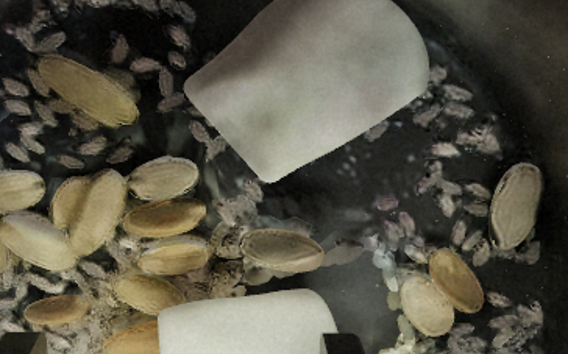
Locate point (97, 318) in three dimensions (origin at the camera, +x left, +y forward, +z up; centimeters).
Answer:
(3.8, 14.4, -2.9)

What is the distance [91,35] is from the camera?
0.426 ft

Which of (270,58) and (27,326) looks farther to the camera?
(27,326)

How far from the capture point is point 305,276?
0.486 feet

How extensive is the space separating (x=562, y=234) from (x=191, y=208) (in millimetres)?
72

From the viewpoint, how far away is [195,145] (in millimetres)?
138

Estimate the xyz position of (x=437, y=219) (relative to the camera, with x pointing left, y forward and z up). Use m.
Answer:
(-0.031, 0.146, -0.008)

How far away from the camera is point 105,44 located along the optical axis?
13.1cm

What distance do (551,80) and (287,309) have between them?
6.2 cm

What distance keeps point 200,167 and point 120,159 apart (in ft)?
0.05

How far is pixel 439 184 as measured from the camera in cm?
14.1

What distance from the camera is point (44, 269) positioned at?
0.472 feet

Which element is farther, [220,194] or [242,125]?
[220,194]

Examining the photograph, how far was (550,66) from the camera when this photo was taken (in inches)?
3.62

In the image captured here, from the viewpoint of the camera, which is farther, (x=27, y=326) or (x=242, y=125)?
(x=27, y=326)

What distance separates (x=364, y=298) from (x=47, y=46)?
0.08 metres

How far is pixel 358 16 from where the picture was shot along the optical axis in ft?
0.36
